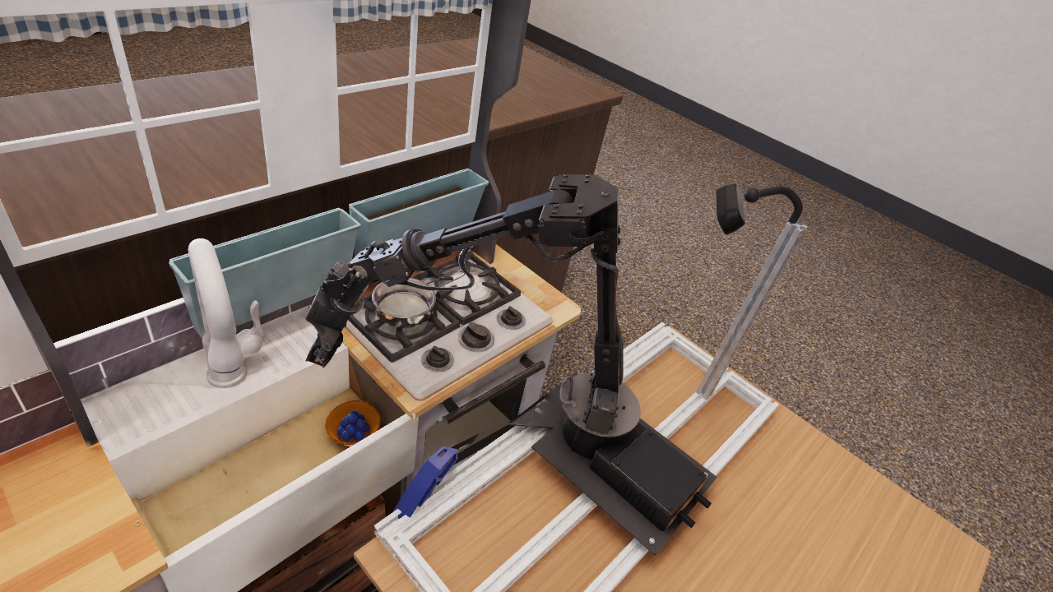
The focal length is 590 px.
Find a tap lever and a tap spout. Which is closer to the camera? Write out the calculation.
Tap lever: pixel (251, 339), depth ≈ 81.1 cm
Tap spout: pixel (209, 284), depth ≈ 61.8 cm
Depths: 61.8 < 81.1
Closer to the camera: tap spout
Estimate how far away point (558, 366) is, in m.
1.694
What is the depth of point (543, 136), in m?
1.399
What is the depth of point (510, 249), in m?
1.575
